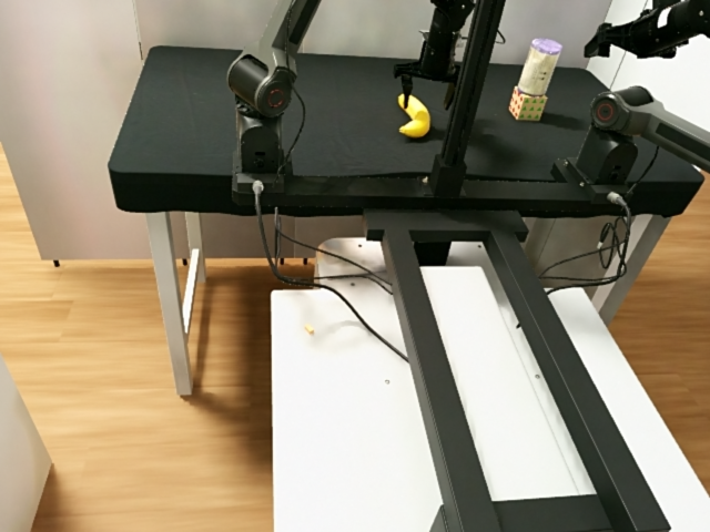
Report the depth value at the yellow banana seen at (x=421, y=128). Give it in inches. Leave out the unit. 45.3
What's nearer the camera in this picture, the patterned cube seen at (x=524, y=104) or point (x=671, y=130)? point (x=671, y=130)
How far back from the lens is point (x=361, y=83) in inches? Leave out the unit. 53.4
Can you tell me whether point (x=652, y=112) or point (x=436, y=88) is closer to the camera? point (x=652, y=112)
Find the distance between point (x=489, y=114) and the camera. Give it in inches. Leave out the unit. 51.1
